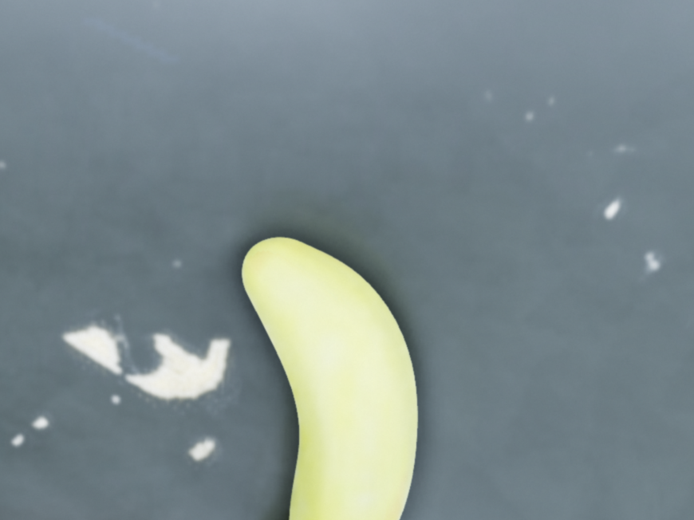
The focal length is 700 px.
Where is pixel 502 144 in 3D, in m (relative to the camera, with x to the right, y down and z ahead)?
(0.035, -0.026, 0.160)

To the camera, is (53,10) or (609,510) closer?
(53,10)

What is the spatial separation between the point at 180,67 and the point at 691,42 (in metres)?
0.111

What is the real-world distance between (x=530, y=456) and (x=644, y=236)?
0.205 feet

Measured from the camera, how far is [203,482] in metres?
0.182

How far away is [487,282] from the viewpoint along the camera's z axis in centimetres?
16.8

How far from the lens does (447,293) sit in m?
0.169

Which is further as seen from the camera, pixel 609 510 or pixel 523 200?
pixel 609 510

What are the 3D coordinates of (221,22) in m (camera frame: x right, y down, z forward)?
(-0.027, -0.051, 0.151)

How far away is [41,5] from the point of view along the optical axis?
149mm

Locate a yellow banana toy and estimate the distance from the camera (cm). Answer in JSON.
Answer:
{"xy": [306, 300], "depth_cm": 14.5}

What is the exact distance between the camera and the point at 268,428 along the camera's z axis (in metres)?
0.178

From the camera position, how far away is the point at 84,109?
0.155 m

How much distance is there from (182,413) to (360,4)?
107 mm

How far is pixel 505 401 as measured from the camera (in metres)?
0.177

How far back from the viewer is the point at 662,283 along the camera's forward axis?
0.170m

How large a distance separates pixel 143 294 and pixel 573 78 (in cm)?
11.0

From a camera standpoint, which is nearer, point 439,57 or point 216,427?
point 439,57
